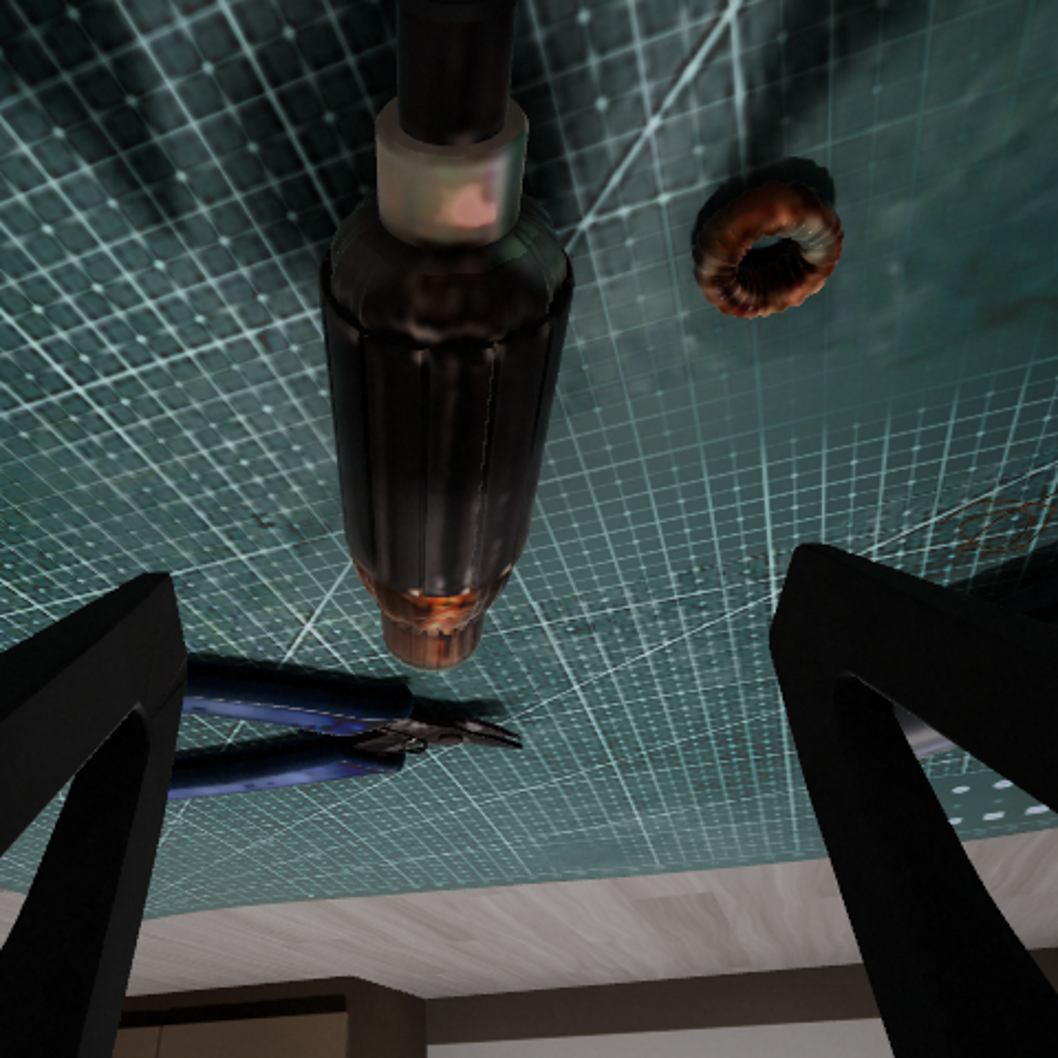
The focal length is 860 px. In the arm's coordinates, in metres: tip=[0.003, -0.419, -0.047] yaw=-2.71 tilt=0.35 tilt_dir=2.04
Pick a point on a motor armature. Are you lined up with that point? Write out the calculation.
Motor armature: at (448, 400)
Going straight down, the gripper lands at: (470, 479)
Offset right in the image ≈ -0.003 m
Offset up in the image ≈ 0.015 m
Image right, in the arm's axes = (cos(yaw), sin(yaw)) = (cos(-2.71), sin(-2.71)) = (-0.908, -0.418)
Image up, in the arm's axes = (-sin(yaw), cos(yaw)) = (0.418, -0.908)
Move = offset right · image right + offset up · image up = -0.003 · (-0.908, -0.418) + 0.015 · (0.418, -0.908) = (0.009, -0.012) m
Target = tip + move = (0.003, -0.419) + (0.009, -0.012) = (0.012, -0.431) m
Distance to move = √(0.009² + (-0.012)²) = 0.015 m
Lined up (within 0.02 m)? 0.015 < 0.02, so yes
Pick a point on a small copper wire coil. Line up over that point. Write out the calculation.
Small copper wire coil: at (799, 281)
Going straight down, the gripper lands at: (470, 479)
Offset right in the image ≈ 0.043 m
Offset up in the image ≈ 0.012 m
Image right, in the arm's axes = (cos(yaw), sin(yaw)) = (cos(-2.71), sin(-2.71)) = (-0.908, -0.418)
Image up, in the arm's axes = (-sin(yaw), cos(yaw)) = (0.418, -0.908)
Move = offset right · image right + offset up · image up = 0.043 · (-0.908, -0.418) + 0.012 · (0.418, -0.908) = (-0.034, -0.029) m
Target = tip + move = (0.003, -0.419) + (-0.034, -0.029) = (-0.031, -0.448) m
Distance to move = √((-0.034)² + (-0.029)²) = 0.045 m
Already lined up (within 0.02 m)? 0.045 ≥ 0.02, so no
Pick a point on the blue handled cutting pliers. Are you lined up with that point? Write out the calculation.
Blue handled cutting pliers: at (203, 691)
Going straight down, the gripper lands at: (470, 479)
Offset right in the image ≈ -0.055 m
Offset up in the image ≈ -0.101 m
Image right, in the arm's axes = (cos(yaw), sin(yaw)) = (cos(-2.71), sin(-2.71)) = (-0.908, -0.418)
Image up, in the arm's axes = (-sin(yaw), cos(yaw)) = (0.418, -0.908)
Move = offset right · image right + offset up · image up = -0.055 · (-0.908, -0.418) + (-0.101) · (0.418, -0.908) = (0.008, 0.115) m
Target = tip + move = (0.003, -0.419) + (0.008, 0.115) = (0.011, -0.304) m
Distance to move = √(0.008² + 0.115²) = 0.115 m
Lined up (within 0.02 m)? 0.115 ≥ 0.02, so no
